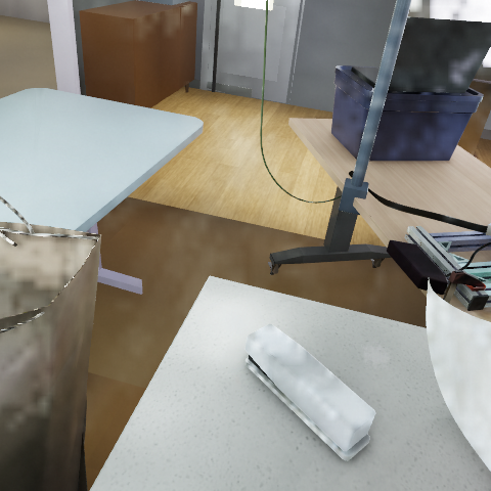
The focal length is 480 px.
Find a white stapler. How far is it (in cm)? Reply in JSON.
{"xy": [266, 350], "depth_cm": 54.1}
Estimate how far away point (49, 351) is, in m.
0.49
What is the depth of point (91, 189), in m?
1.27
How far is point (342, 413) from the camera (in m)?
0.48
